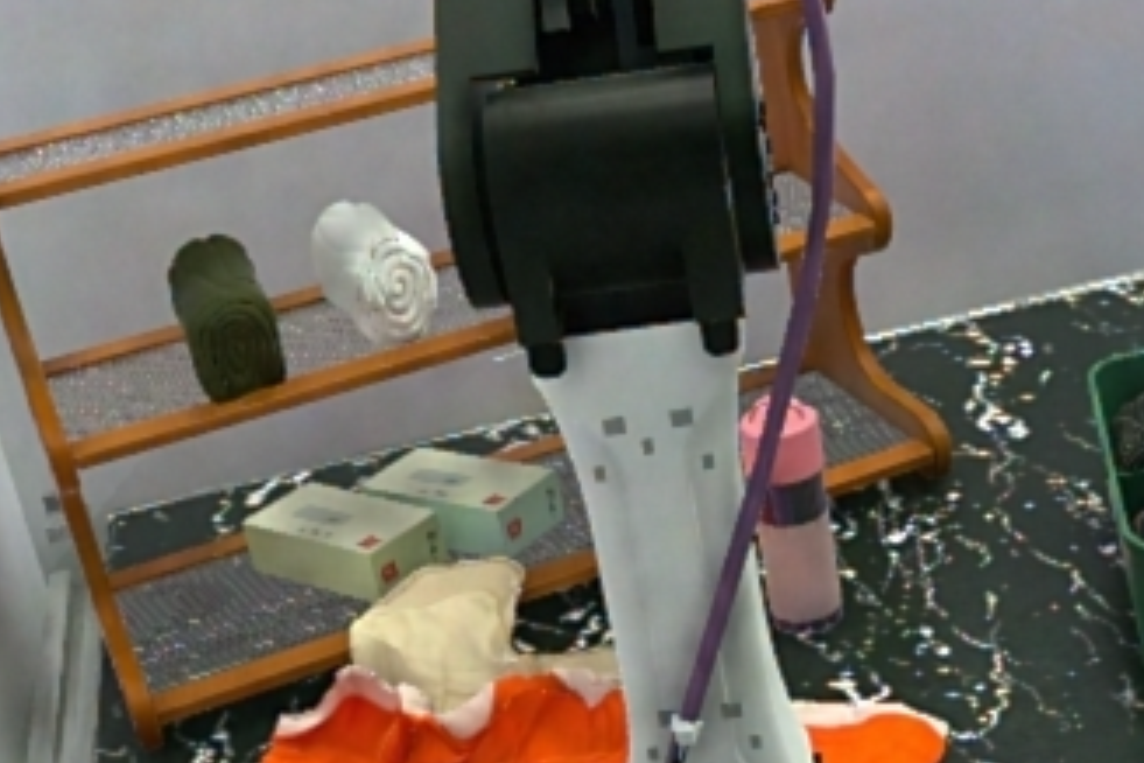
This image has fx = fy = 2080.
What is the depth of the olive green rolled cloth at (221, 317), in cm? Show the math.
Physical span ≈ 4.9 cm
Edge pixels: (182, 331), (272, 301)
Apparent span = √((272 - 182)² + (331 - 301)²) = 95 px
Distance from the camera = focal length × physical span / apparent span = 2080 × 4.9 / 95 = 107.3 cm
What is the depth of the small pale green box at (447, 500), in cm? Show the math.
Physical span ≈ 12.1 cm
Edge pixels: (360, 486), (559, 519)
Apparent span = √((559 - 360)² + (519 - 486)²) = 202 px
Distance from the camera = focal length × physical span / apparent span = 2080 × 12.1 / 202 = 124.6 cm
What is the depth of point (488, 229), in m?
0.588
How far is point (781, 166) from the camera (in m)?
1.327
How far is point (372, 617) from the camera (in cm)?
112.3
